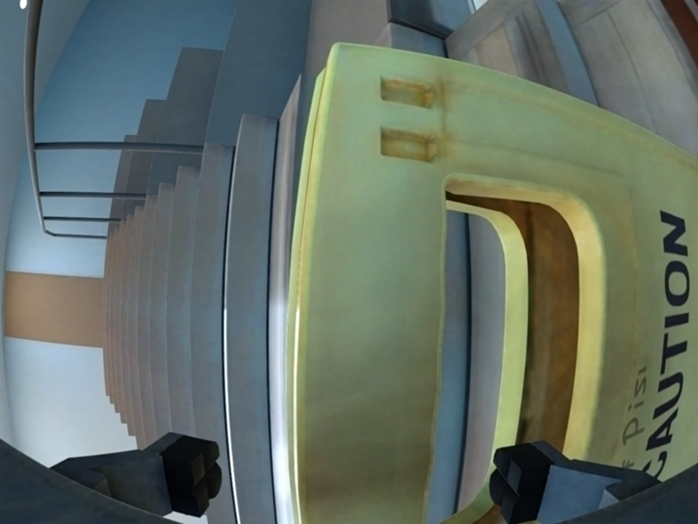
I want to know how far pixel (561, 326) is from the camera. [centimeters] The estimated depth of pixel (561, 326) from the camera is 17.1 cm.
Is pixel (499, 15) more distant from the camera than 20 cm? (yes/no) Yes
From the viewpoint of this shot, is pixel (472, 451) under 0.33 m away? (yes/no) No
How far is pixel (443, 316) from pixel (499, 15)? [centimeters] Pixel (443, 316) and pixel (499, 15) sit about 79.3 cm from each other.
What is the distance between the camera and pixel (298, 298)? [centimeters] The camera sees pixel (298, 298) at a depth of 7.6 cm.
